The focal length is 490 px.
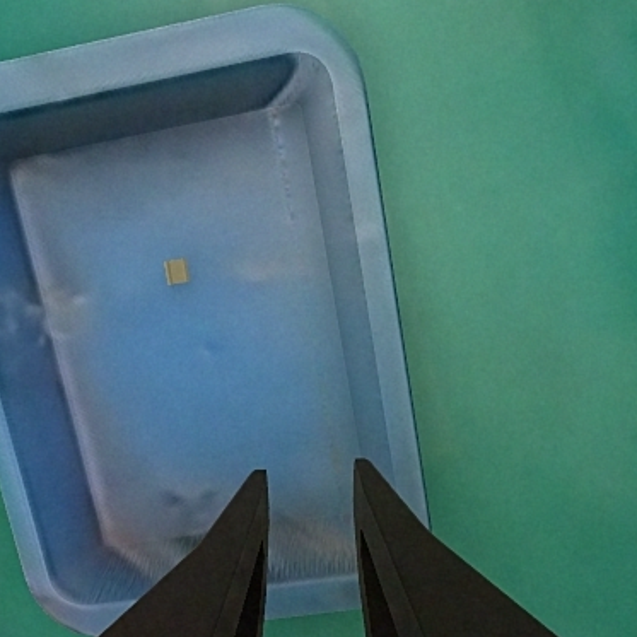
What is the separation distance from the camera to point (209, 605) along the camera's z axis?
0.062m

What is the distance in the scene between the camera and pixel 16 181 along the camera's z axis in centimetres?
13.8

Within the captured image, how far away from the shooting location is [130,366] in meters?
0.146

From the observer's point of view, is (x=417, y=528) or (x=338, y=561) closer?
(x=417, y=528)

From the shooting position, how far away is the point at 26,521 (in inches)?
5.31

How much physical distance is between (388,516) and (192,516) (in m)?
0.095

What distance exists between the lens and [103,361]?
0.479ft

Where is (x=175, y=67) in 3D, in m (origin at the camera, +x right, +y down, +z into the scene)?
(-0.036, -0.061, 0.119)

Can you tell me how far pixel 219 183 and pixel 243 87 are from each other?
1.02 inches

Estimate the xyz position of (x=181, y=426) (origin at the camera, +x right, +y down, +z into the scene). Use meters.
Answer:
(-0.043, 0.033, 0.149)

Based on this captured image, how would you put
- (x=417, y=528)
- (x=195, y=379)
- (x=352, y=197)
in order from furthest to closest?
(x=195, y=379) → (x=352, y=197) → (x=417, y=528)

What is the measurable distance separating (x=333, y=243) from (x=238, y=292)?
3.2 cm

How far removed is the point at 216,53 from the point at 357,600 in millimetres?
149

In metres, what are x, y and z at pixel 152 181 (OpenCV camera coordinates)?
(-0.048, -0.039, 0.139)

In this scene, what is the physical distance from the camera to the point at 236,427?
149 mm

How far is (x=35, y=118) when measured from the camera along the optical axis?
124mm

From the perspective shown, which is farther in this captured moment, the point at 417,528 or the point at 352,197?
the point at 352,197

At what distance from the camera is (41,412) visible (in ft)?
0.459

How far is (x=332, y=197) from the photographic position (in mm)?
132

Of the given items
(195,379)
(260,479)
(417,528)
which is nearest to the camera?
(417,528)

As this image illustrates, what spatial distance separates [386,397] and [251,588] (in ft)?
0.187

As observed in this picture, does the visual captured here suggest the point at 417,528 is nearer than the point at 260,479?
Yes

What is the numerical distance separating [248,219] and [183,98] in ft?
0.116
